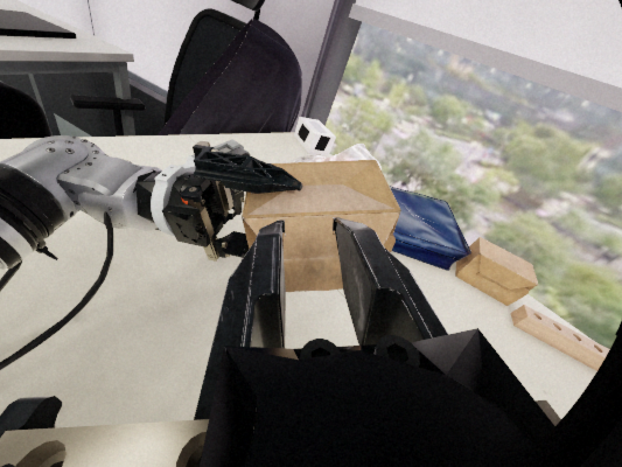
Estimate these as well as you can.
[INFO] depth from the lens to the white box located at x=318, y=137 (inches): 29.1
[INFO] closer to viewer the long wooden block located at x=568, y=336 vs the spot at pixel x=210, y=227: spot at pixel x=210, y=227
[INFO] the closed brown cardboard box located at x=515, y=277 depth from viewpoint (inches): 18.9
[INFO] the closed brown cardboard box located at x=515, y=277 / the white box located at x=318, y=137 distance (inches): 21.9
